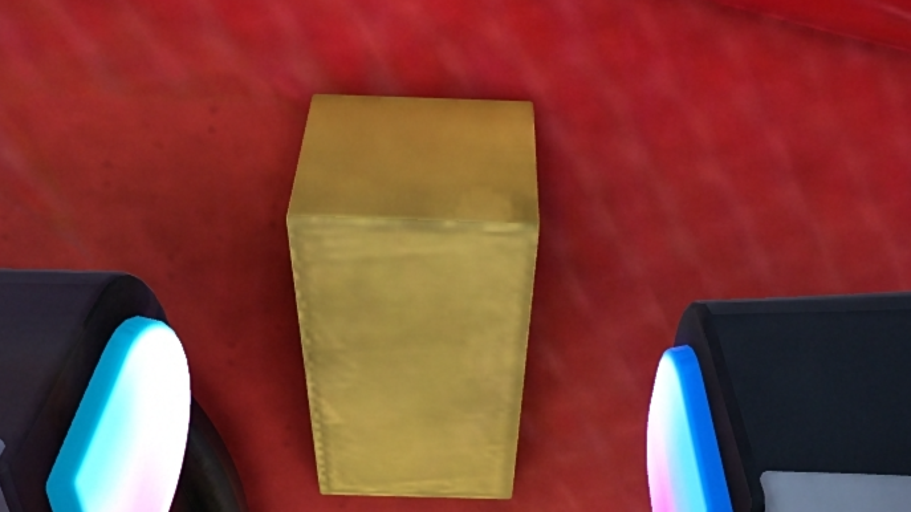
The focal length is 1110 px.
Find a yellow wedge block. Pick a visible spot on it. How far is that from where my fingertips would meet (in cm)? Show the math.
Where the fingertips would meet: at (420, 331), depth ~ 10.6 cm
Yellow wedge block: at (426, 313), depth ~ 14.0 cm
Forward = object depth - fingertip depth = 14.0 - 10.6 = 3.4 cm
Right of the fingertips ~ -0.1 cm
Down from the fingertips ~ 0.0 cm
Total distance = sqrt(forward**2 + right**2 + down**2) = sqrt(3.4**2 + (-0.1)**2 + 0.0**2) = 3.4 cm
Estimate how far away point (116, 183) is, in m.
0.15
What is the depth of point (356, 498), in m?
0.17
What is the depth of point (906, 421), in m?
0.08
